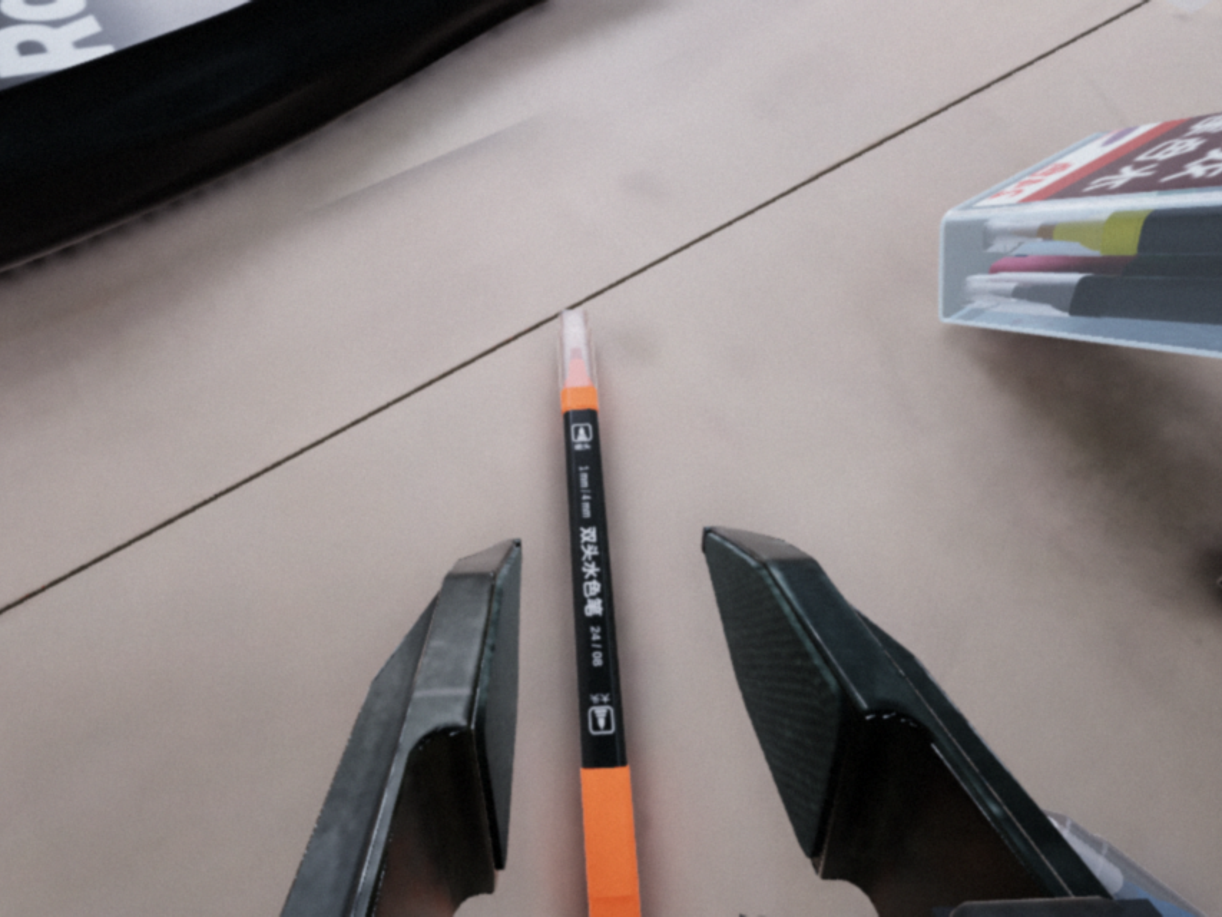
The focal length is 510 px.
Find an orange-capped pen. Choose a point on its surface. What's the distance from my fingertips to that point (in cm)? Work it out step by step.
Where the fingertips would meet: pixel (614, 545), depth ≈ 10.2 cm
Orange-capped pen: pixel (590, 591), depth ≈ 12.0 cm
Forward = object depth − fingertip depth = 12.0 − 10.2 = 1.8 cm
Right of the fingertips ≈ -0.4 cm
Down from the fingertips ≈ 1.4 cm
Distance = √(forward² + right² + down²) = √(1.8² + (-0.4)² + 1.4²) = 2.3 cm
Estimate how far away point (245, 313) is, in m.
0.17
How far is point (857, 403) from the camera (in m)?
0.15
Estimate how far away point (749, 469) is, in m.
0.15
